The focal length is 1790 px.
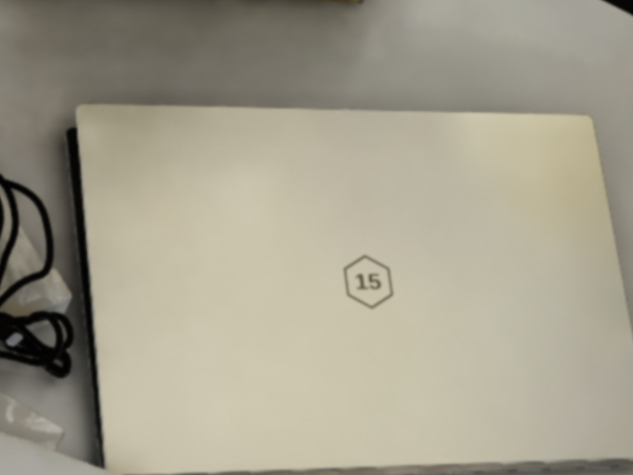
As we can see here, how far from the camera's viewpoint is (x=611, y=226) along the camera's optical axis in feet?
3.761

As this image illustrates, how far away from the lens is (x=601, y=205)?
45.25 inches

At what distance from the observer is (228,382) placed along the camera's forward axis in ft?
3.366

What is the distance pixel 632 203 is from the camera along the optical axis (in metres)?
1.204

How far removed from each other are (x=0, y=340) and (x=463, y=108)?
39.5cm

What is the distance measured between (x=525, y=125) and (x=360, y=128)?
113mm

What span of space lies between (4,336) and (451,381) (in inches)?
11.11

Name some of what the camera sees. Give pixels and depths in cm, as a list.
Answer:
- silver laptop [505,301]: 110.4 cm

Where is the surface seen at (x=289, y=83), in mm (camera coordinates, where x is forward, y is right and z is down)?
(1159, -17, -99)

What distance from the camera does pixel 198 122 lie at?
1.075 metres

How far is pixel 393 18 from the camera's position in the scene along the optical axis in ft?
3.965

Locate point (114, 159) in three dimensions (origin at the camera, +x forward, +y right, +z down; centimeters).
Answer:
(104.9, -11.9, -4.6)

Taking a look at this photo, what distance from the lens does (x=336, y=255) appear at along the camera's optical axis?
1.076 meters

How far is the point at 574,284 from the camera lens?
112.4 cm
